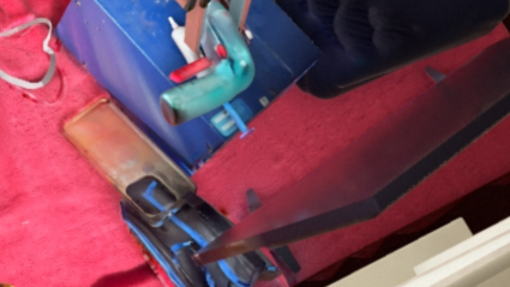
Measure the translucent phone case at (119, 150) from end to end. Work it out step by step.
Real span ≈ 16.6 cm
Edges: (80, 111), (178, 210)
Span in the image = √((178 − 80)² + (210 − 111)²) = 139 px
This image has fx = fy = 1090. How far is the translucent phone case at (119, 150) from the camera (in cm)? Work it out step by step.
Distance = focal length × real span ÷ span in the image = 1090 × 16.6 ÷ 139 = 130.2 cm
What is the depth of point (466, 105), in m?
1.101
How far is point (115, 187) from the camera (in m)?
1.269
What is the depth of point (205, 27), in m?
1.175
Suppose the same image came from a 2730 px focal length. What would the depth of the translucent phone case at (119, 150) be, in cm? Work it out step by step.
Distance = focal length × real span ÷ span in the image = 2730 × 16.6 ÷ 139 = 326.0 cm
